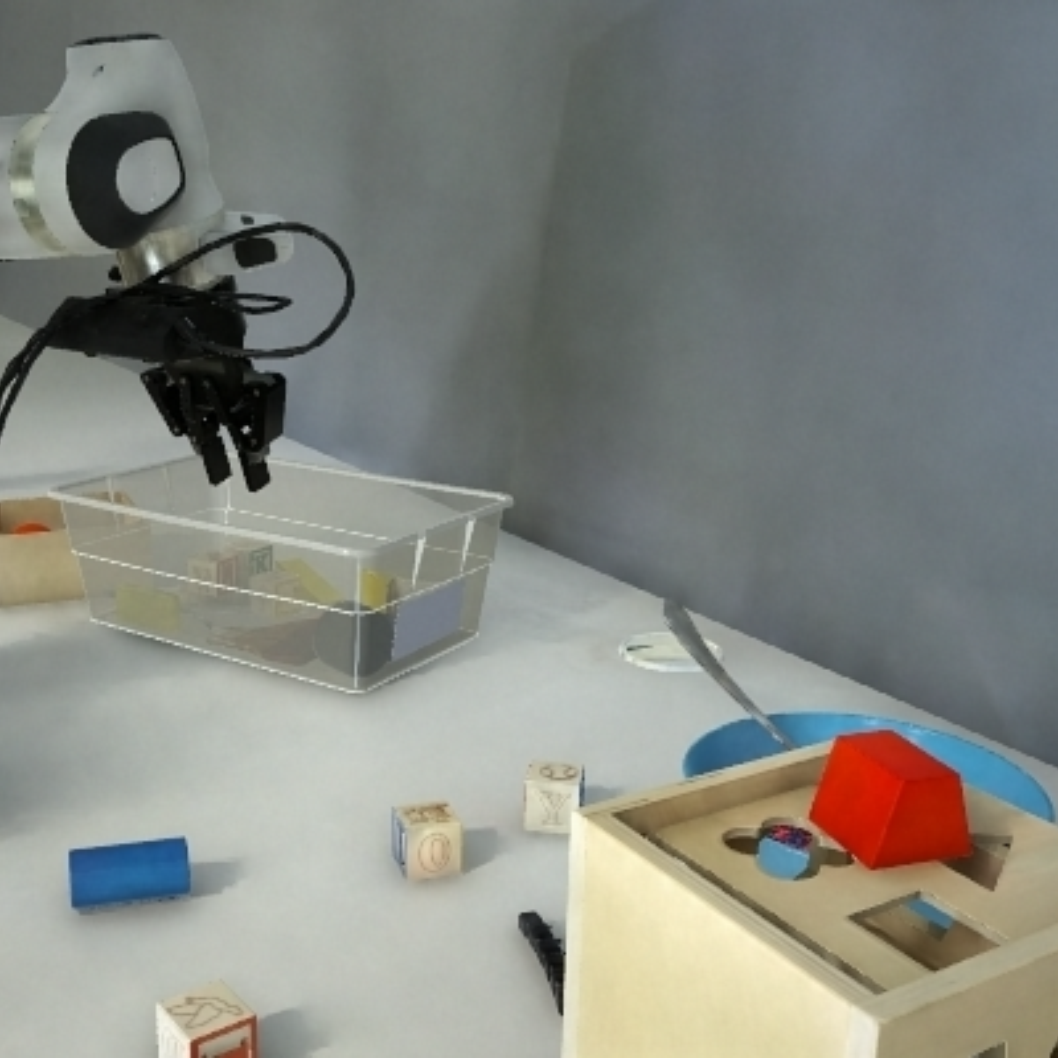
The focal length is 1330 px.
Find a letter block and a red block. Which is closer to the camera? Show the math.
Letter block: pixel (543, 810), depth ≈ 74.2 cm
Red block: pixel (890, 794), depth ≈ 44.8 cm
Comparison: 44.8 < 74.2
Closer to the camera: red block
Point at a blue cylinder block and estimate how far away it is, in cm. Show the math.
Location: (136, 876)
Edges: (68, 879), (190, 864)
Size in the image = √((190 − 68)² + (879 − 864)²) = 123 px
True size ≈ 5.8 cm
Distance = focal length × true size / size in the image = 1330 × 5.8 / 123 = 62.7 cm
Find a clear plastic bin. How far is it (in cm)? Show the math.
Location: (419, 588)
Edges: (69, 537), (484, 601)
Size in the image = √((484 − 69)² + (601 − 537)²) = 420 px
True size ≈ 33.1 cm
Distance = focal length × true size / size in the image = 1330 × 33.1 / 420 = 104.8 cm
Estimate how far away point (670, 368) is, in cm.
111.8
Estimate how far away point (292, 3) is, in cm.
167.4
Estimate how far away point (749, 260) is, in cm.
102.1
